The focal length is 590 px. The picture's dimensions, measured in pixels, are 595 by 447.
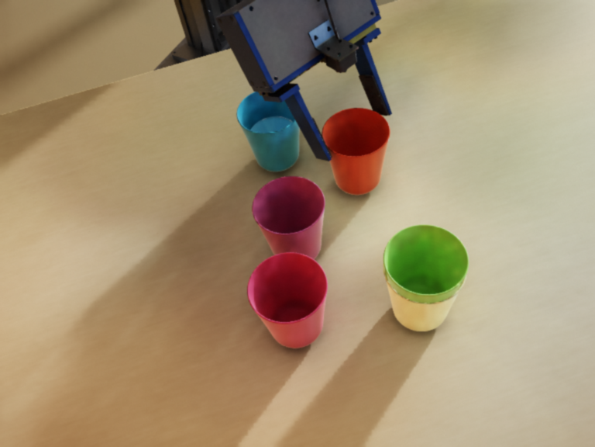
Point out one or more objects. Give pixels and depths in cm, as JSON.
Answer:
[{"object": "green plastic cup", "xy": [433, 259], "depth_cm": 59.3}, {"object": "orange plastic cup", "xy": [345, 143], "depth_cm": 72.1}, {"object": "pink plastic cup", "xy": [291, 297], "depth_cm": 63.3}, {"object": "purple plastic cup", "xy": [295, 227], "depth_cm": 69.5}, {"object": "pale yellow plastic cup", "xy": [424, 318], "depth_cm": 56.7}]

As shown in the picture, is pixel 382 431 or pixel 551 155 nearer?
pixel 382 431

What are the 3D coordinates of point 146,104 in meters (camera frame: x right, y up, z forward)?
(-0.222, 0.174, 0.862)

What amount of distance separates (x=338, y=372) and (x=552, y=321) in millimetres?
224

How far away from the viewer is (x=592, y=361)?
1.879ft

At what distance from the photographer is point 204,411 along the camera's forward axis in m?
0.59

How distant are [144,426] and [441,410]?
0.29 m

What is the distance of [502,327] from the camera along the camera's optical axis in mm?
603

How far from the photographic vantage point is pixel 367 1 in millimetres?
616

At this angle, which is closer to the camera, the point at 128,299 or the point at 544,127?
the point at 128,299

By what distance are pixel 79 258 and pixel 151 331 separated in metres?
0.15

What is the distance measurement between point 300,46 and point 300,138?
0.21 m

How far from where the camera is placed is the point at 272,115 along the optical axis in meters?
0.75

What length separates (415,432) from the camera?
0.55m

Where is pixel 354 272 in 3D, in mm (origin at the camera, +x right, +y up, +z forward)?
(64, -54, 660)

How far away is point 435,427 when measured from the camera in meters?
0.55

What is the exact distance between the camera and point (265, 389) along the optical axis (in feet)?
1.95

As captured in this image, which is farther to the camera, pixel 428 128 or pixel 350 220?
pixel 428 128
